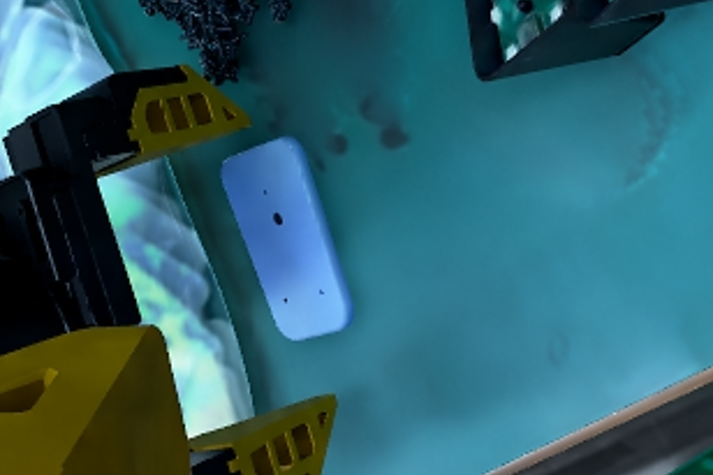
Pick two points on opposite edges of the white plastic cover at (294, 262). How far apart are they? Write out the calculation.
Real size ≈ 7.1 cm
Edge pixels: (256, 146), (319, 335)
Size in pixels = √((319 − 256)² + (335 − 146)²) = 199 px
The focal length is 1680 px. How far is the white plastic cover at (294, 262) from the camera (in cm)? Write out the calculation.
Distance = focal length × real size / size in pixels = 1680 × 7.1 / 199 = 59.9 cm
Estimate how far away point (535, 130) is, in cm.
50.0
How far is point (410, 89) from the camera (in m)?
0.536
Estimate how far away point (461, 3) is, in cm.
51.0
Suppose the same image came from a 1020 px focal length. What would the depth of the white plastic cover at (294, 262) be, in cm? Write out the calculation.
Distance = focal length × real size / size in pixels = 1020 × 7.1 / 199 = 36.4 cm
